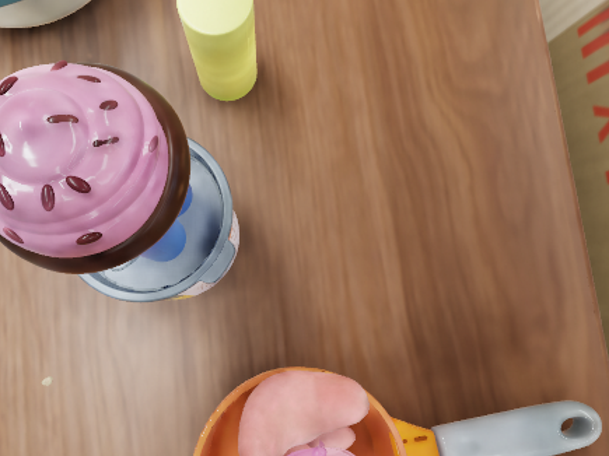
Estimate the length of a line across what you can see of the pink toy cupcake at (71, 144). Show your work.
Actual size ≈ 4.5 cm
Edge pixels: (43, 64), (115, 267)
Size in the image = √((115 - 43)² + (267 - 64)²) = 215 px
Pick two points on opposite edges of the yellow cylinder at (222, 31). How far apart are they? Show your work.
Actual size ≈ 2.9 cm
Edge pixels: (184, 34), (254, 30)
Size in the image = √((254 - 184)² + (34 - 30)²) = 70 px
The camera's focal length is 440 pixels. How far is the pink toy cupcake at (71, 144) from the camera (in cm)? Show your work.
Distance = focal length · actual size / size in the image = 440 · 4.5 / 215 = 9.2 cm
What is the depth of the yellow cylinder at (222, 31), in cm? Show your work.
Distance = focal length · actual size / size in the image = 440 · 2.9 / 70 = 18.2 cm
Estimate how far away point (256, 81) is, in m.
0.230
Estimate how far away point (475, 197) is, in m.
0.220
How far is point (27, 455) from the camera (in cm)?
21.2
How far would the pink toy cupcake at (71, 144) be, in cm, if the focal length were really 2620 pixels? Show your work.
Distance = focal length · actual size / size in the image = 2620 · 4.5 / 215 = 54.8 cm
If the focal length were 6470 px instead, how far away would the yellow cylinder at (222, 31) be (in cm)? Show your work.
Distance = focal length · actual size / size in the image = 6470 · 2.9 / 70 = 268.0 cm
